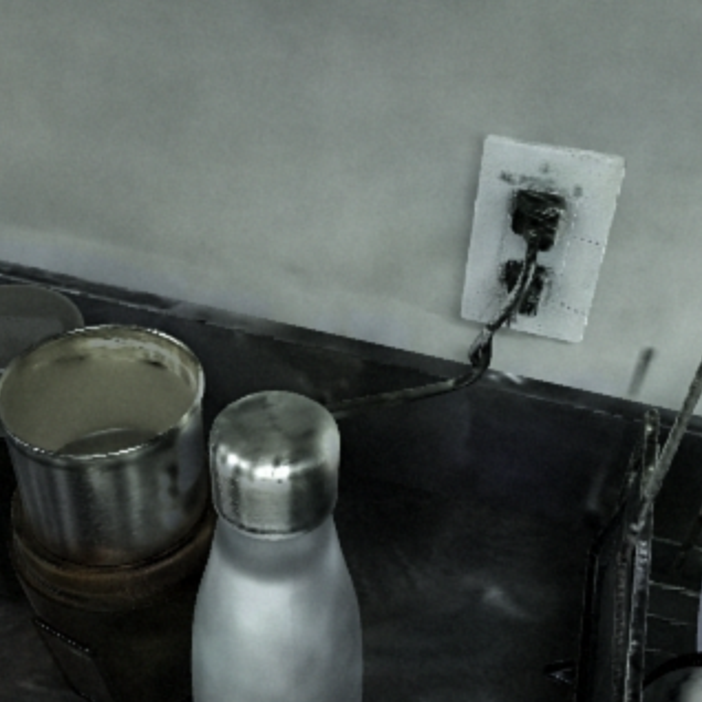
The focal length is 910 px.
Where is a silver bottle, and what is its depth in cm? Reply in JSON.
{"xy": [270, 678], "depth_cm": 31.9}
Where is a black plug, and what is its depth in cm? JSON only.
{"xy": [541, 232], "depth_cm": 46.1}
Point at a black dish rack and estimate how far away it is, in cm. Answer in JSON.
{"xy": [661, 599], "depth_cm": 54.1}
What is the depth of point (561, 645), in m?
0.538
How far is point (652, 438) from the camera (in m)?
0.430
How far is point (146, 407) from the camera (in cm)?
45.4
